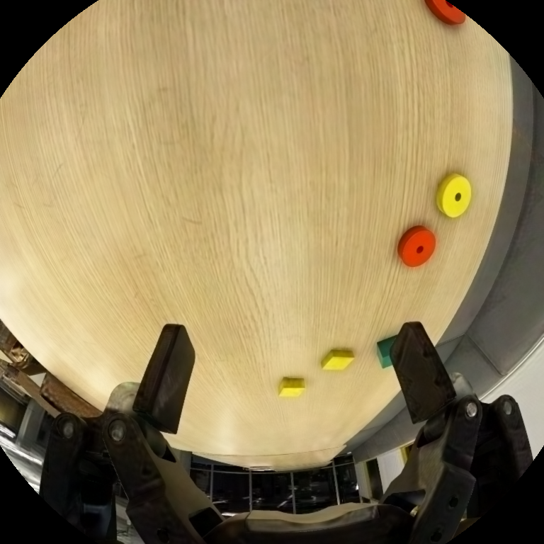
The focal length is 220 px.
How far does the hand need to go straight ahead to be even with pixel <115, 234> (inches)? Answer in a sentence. Moving straight along its axis, the tool tip reaches the level of pixel <115, 234> after 2.9 inches.
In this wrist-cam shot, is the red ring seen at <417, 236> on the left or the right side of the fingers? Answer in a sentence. Compared with the jaws, the red ring seen at <417, 236> is off to the right.
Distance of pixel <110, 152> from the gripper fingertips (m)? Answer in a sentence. From the fingertips, the distance to pixel <110, 152> comes to 0.159 meters.
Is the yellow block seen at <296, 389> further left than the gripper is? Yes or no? No.
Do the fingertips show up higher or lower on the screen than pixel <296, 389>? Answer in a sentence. The fingertips are higher in the image.
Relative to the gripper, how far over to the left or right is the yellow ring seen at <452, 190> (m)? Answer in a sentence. In the left-right direction, the yellow ring seen at <452, 190> is displaced from the claw by 0.130 meters to the right.
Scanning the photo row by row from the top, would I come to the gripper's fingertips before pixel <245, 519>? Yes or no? Yes.
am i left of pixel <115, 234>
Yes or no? No.
